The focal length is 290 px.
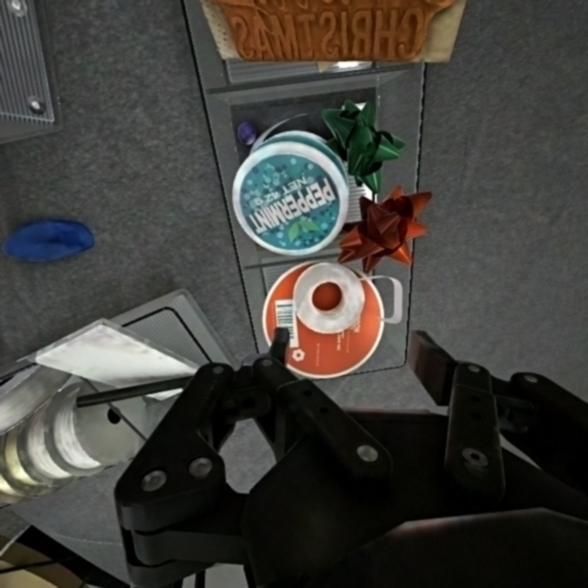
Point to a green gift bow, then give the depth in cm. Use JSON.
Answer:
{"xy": [356, 142], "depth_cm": 18.4}

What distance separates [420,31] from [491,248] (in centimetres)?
21.0

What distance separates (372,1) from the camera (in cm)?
13.4

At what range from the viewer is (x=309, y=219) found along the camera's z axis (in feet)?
0.65

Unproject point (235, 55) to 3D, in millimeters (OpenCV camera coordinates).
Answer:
(-36, -148, 182)

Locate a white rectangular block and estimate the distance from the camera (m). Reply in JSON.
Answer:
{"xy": [108, 362], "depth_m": 0.237}

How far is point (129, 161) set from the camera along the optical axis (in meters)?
0.22

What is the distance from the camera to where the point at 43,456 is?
243 millimetres

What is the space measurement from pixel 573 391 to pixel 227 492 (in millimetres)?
498

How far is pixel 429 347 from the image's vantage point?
0.14 meters

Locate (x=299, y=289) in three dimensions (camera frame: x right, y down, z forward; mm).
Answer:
(4, -3, 219)

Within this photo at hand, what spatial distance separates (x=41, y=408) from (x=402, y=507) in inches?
12.79

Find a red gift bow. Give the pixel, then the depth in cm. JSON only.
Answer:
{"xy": [376, 237], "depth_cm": 19.0}

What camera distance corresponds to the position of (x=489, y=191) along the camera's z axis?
258mm

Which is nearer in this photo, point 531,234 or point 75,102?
point 75,102

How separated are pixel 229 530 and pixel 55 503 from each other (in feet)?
1.64

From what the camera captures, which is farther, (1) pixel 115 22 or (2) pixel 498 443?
(1) pixel 115 22

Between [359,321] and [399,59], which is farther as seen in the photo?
[359,321]

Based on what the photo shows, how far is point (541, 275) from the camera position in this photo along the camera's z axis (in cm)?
30.0

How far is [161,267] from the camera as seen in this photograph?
10.31 inches
